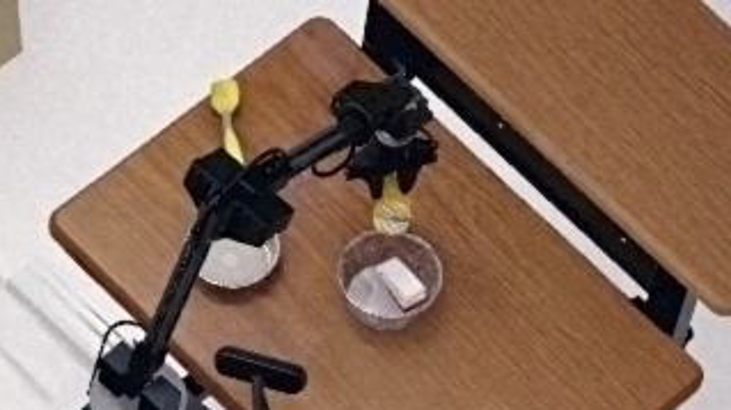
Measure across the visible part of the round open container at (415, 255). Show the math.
True size ≈ 11.3 cm
Edges: (350, 313), (423, 240)
Apparent size = √((423 − 350)² + (313 − 240)²) = 103 px
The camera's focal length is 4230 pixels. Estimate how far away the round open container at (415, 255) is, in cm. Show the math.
Depth = focal length × true size / apparent size = 4230 × 11.3 / 103 = 464.1 cm
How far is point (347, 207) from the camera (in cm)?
459.9
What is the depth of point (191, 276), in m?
4.187
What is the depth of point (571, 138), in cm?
450.9
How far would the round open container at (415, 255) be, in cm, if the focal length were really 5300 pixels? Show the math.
Depth = focal length × true size / apparent size = 5300 × 11.3 / 103 = 581.5 cm
